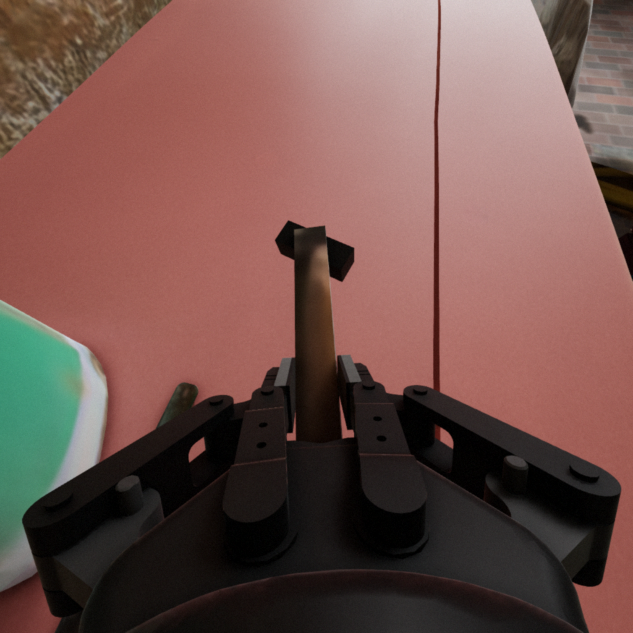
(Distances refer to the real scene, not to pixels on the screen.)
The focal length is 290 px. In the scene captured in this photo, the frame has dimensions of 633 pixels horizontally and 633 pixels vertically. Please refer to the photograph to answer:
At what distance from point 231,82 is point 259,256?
398 millimetres

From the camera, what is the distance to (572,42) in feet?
3.568

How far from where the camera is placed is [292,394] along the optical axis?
12.9 centimetres

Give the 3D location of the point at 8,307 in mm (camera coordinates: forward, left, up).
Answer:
(206, 219, 6)

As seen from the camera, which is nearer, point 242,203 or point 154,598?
point 154,598

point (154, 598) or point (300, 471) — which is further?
point (300, 471)

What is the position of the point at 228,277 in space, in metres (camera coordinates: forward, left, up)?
(0.328, 0.100, 0.044)

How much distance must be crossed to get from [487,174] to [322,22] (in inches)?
21.77

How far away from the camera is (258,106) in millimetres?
480

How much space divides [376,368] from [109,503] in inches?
9.02

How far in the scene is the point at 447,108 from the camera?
0.469 m

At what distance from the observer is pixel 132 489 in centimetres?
6.9

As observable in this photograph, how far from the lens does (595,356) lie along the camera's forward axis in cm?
27.5

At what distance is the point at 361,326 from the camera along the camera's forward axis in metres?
0.293

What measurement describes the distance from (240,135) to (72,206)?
0.840 feet

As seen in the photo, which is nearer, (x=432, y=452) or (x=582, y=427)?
(x=432, y=452)

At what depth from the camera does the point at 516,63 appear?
531 mm
